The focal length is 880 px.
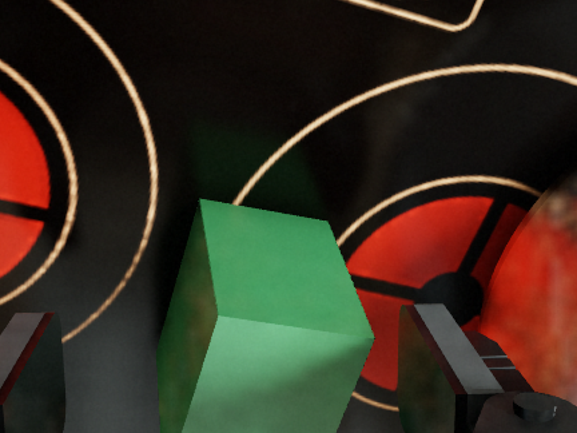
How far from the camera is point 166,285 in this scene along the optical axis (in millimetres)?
178

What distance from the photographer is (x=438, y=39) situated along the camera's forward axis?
160 mm

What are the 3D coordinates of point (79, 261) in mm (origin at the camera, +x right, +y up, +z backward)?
(-41, -9, -171)

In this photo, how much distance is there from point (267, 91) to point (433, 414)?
0.210ft

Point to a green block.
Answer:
(222, 373)

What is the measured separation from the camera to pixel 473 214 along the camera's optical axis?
18.1 cm

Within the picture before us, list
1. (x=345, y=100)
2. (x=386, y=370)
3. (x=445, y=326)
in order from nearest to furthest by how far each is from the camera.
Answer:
(x=445, y=326)
(x=345, y=100)
(x=386, y=370)

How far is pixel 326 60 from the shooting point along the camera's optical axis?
0.521 ft

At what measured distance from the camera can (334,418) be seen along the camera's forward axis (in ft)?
0.498

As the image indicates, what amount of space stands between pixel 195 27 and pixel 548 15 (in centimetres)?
6.4

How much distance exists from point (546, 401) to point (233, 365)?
0.051m

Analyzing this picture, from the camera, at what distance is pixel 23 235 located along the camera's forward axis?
6.55 inches

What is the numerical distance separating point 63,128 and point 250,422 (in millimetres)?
61

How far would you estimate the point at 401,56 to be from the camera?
0.528ft

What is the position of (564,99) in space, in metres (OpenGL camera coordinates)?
(0.053, 0.022, -0.171)

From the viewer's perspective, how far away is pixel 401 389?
15.5cm

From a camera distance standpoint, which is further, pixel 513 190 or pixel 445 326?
pixel 513 190

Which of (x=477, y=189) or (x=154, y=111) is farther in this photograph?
(x=477, y=189)
